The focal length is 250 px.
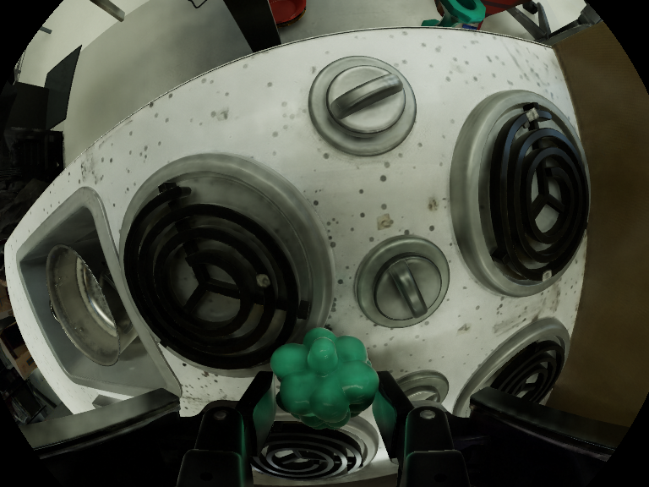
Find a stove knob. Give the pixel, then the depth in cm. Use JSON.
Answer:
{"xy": [405, 275], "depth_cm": 10.6}

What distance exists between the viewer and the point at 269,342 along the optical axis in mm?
122

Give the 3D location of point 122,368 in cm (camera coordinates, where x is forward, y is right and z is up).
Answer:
(17.5, -21.6, -13.3)

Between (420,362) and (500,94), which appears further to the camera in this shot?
(420,362)

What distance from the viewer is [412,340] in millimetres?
136

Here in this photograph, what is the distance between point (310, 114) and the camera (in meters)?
0.105

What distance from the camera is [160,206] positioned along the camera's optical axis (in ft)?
0.338

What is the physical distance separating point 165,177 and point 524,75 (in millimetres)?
228

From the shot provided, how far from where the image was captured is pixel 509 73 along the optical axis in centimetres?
9.8

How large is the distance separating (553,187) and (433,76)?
10.5cm

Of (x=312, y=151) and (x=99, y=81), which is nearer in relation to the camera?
(x=312, y=151)

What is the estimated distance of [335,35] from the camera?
9.8 cm

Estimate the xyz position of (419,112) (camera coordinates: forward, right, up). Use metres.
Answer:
(0.107, 0.049, 0.068)

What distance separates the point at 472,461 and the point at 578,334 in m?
0.222

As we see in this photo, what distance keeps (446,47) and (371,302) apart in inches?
6.01

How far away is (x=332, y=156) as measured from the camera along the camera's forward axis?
113 mm

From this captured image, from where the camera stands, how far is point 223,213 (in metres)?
0.102
